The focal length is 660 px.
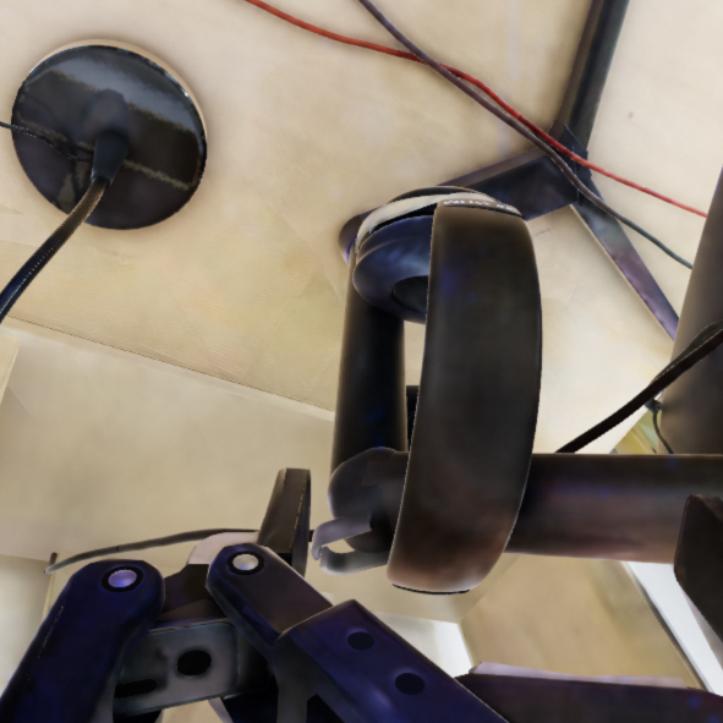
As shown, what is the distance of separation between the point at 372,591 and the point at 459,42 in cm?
58.8

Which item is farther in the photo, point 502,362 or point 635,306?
point 635,306

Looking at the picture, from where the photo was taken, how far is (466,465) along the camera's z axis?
0.804 ft

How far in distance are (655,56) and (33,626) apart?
71.7 cm

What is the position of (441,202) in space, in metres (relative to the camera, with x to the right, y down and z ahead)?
(0.036, -0.072, 0.295)

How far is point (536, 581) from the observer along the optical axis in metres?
0.754

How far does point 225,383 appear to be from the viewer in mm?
569

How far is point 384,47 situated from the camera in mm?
439

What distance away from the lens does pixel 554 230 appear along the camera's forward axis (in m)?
0.555

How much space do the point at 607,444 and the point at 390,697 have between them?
0.710 meters

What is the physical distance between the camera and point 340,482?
31.0 centimetres

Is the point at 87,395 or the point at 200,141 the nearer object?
the point at 200,141

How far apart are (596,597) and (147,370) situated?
0.498 metres

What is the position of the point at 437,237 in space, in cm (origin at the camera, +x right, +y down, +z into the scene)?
(3.1, -5.1, 26.9)

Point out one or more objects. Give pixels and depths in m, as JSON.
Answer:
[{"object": "red cable", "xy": [536, 130], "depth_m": 0.480}, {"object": "dark cable", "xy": [510, 120], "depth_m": 0.463}, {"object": "black cable", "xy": [600, 426], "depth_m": 0.337}]

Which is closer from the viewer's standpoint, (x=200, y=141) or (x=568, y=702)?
(x=568, y=702)

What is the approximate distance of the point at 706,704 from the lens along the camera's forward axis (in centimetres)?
8.6

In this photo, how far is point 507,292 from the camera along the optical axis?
0.825 feet
